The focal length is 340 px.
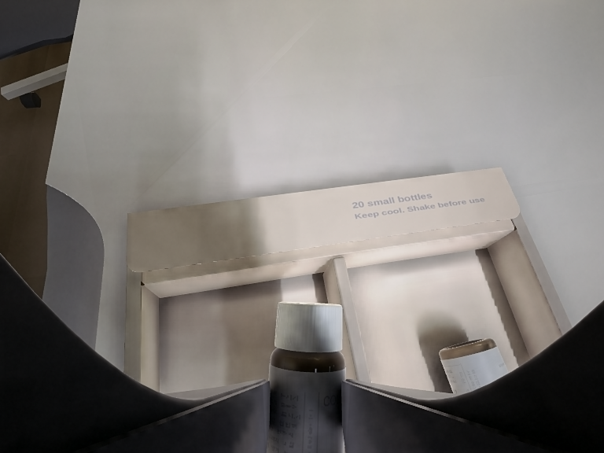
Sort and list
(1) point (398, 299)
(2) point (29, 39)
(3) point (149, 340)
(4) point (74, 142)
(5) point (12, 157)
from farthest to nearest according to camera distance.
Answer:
1. (5) point (12, 157)
2. (2) point (29, 39)
3. (4) point (74, 142)
4. (1) point (398, 299)
5. (3) point (149, 340)

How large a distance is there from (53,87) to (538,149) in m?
1.380

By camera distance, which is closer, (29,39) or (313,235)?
(313,235)

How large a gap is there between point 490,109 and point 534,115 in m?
0.029

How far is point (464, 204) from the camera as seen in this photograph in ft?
0.524

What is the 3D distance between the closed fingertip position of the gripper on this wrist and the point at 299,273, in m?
0.070

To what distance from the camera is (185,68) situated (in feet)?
0.725

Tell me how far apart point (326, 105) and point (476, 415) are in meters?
0.209

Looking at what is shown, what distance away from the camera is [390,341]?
6.27 inches

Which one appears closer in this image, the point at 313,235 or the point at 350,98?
the point at 313,235

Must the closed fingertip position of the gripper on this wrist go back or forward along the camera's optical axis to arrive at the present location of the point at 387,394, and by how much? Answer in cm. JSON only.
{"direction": "back", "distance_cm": 4.5}

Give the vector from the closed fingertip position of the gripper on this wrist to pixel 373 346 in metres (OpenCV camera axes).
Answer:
(0.033, 0.007, 0.058)

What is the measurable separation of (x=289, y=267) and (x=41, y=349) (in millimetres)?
136

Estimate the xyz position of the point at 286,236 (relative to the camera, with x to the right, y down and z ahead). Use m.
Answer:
(-0.007, 0.004, 0.149)

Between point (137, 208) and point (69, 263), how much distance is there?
0.140ft

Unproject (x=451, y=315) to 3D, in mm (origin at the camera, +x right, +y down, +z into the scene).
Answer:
(74, 44, 165)

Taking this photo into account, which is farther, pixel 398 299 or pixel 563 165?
pixel 563 165

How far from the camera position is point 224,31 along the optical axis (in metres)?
0.236

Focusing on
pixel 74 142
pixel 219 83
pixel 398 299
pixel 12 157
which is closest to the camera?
pixel 398 299

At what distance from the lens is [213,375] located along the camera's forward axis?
150 millimetres

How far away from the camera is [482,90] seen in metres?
0.228

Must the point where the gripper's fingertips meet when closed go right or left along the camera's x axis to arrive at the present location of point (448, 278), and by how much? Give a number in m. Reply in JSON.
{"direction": "right", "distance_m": 0.075}

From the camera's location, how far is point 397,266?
0.174m

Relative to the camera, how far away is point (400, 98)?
0.221m

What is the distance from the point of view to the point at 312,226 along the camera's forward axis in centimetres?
15.1

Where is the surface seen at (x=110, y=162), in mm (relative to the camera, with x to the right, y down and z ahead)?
(-109, -36, 191)

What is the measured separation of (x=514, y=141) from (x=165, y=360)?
235 millimetres
